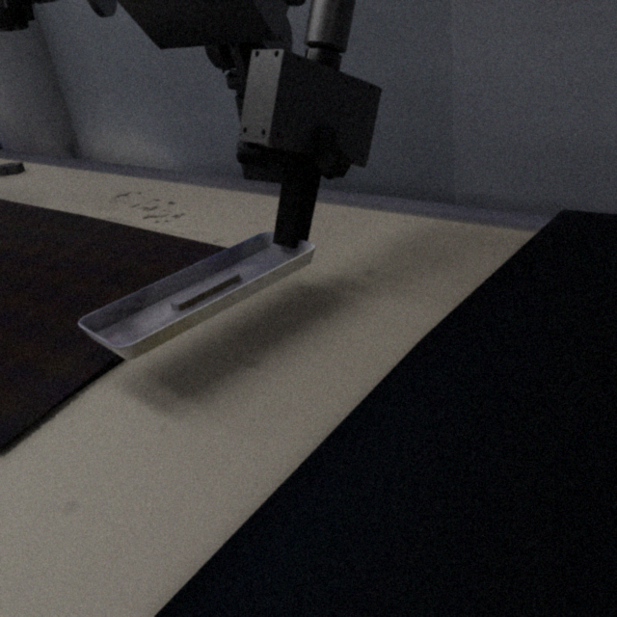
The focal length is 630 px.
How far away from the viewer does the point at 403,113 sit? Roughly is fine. 189 centimeters.
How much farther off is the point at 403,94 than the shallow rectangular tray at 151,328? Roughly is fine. 131 centimeters.
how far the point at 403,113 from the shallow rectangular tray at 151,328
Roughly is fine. 153 centimeters.
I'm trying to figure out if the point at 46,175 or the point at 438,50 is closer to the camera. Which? The point at 46,175.
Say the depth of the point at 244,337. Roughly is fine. 61 centimeters.
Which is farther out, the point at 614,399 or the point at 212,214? The point at 212,214.
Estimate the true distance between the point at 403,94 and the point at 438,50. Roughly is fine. 17 centimeters.
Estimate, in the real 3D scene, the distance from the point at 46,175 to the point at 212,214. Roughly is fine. 51 centimeters.
